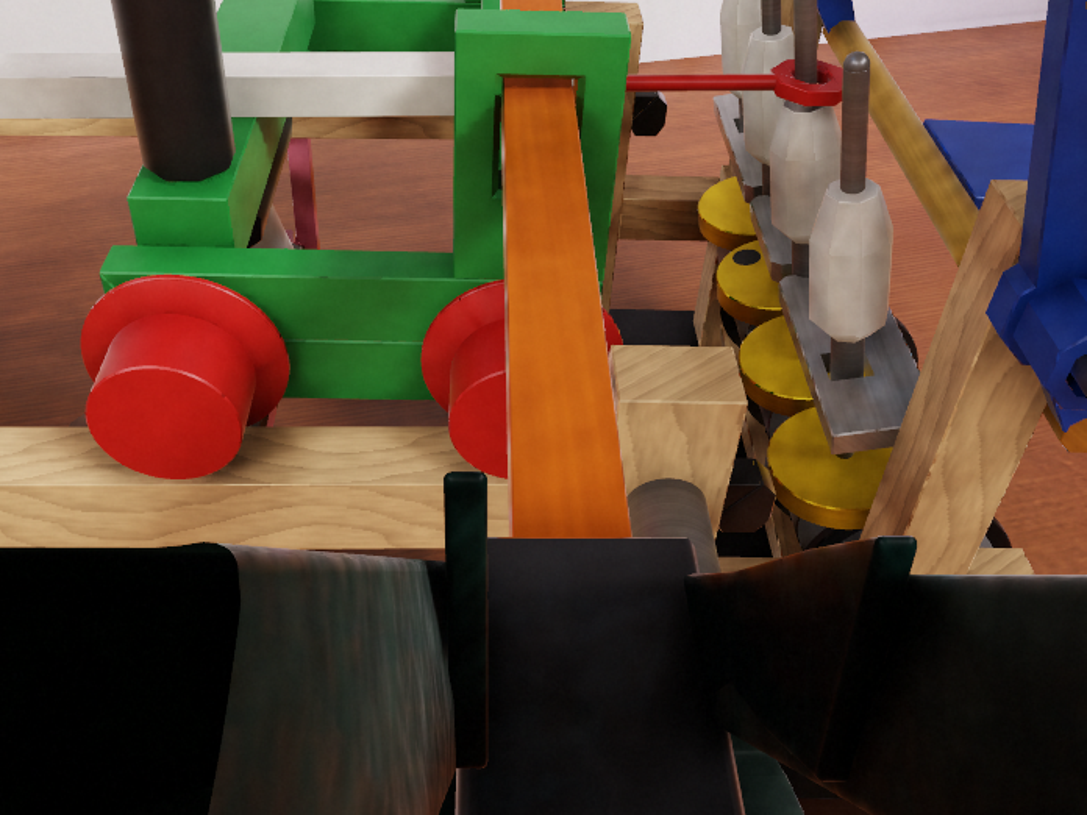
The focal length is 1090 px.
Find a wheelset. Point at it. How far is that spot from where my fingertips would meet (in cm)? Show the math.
Where the fingertips would meet: pixel (572, 659), depth ≈ 9.0 cm
Wheelset: pixel (169, 420), depth ≈ 16.8 cm
Ahead = object depth − fingertip depth = 16.8 − 9.0 = 7.8 cm
Right of the fingertips ≈ -5.6 cm
Down from the fingertips ≈ -1.6 cm
Straight-line distance = √(ahead² + right² + down²) = √(7.8² + (-5.6)² + (-1.6)²) = 9.7 cm
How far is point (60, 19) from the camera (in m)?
0.451
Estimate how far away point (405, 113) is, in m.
0.195
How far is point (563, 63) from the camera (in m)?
0.150
